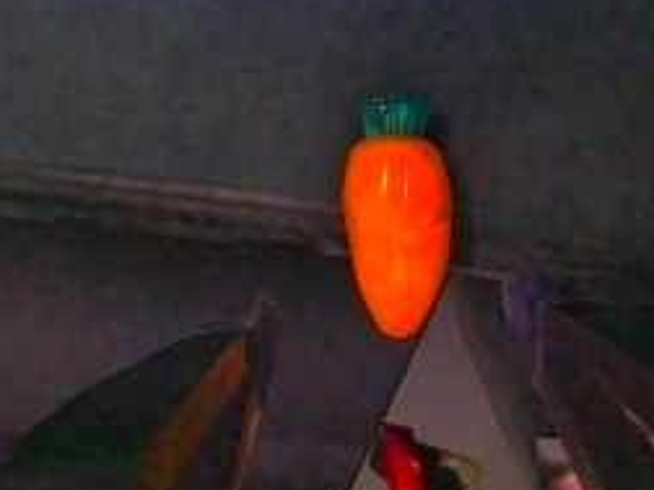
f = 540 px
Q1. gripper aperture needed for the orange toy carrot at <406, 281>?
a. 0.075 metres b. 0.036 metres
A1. b.

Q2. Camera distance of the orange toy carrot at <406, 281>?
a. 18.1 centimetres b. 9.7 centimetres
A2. a.

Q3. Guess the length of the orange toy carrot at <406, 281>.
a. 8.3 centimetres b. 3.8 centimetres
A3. a.

